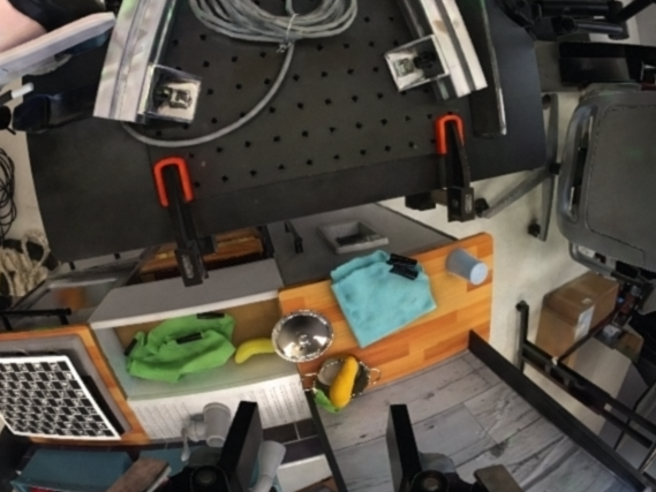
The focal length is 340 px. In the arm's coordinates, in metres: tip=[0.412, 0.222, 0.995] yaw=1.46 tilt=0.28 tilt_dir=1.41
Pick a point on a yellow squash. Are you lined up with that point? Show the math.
Yellow squash: at (339, 401)
Spot straight below the gripper: (253, 180)
Error right in the image ~ 0.092 m
Error up in the image ~ -0.297 m
Image right, in the arm's axes = (cos(yaw), sin(yaw)) = (cos(1.46), sin(1.46)) = (0.111, 0.994)
Image up, in the arm's axes = (-sin(yaw), cos(yaw)) = (-0.994, 0.111)
Move = error right * image right + error up * image up = 0.092 * (0.111, 0.994) + (-0.297) * (-0.994, 0.111) = (0.305, 0.058) m
Target = tip + move = (0.412, 0.222) + (0.305, 0.058) = (0.717, 0.280) m
Distance to move = sqrt(0.305**2 + 0.058**2) = 0.310 m
Lined up (within 0.02 m)? 0.310 >= 0.02, so no
